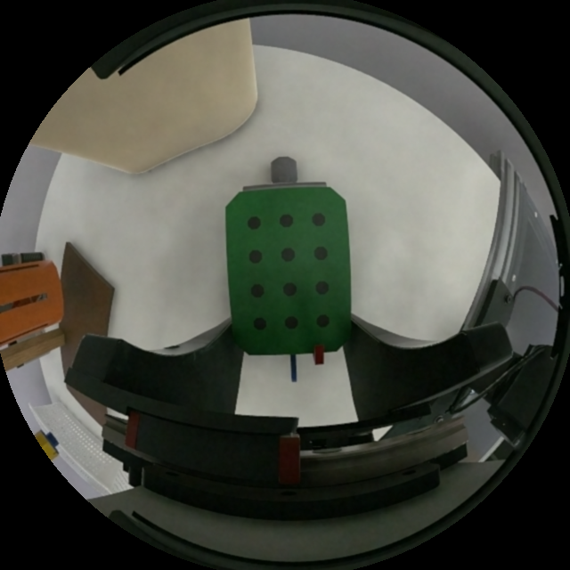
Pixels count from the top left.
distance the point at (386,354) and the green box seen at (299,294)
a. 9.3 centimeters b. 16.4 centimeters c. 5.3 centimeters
c
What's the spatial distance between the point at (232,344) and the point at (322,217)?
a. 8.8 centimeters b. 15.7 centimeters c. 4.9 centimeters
a
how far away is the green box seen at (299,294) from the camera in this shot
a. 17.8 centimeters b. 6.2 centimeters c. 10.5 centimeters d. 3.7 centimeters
c
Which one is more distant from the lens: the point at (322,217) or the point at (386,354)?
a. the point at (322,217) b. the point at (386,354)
a
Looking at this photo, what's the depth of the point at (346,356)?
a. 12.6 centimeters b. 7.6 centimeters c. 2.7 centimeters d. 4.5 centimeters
a
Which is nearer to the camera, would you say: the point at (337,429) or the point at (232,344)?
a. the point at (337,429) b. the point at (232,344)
a
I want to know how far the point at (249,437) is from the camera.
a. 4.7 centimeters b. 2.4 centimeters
b
